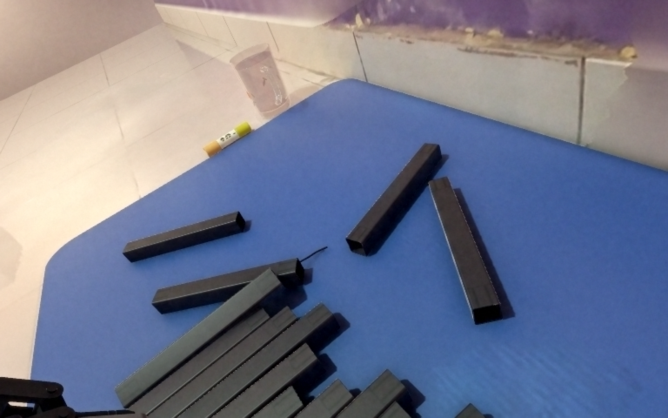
From the viewpoint of this photo, the surface at <460, 128> is 530 millimeters away.
The actual distance between the dark square bar near <182, 377> and the black square tube near <449, 205> is close to 288 millimeters.
The range from the camera to the black square tube near <449, 205> is 397 millimeters.
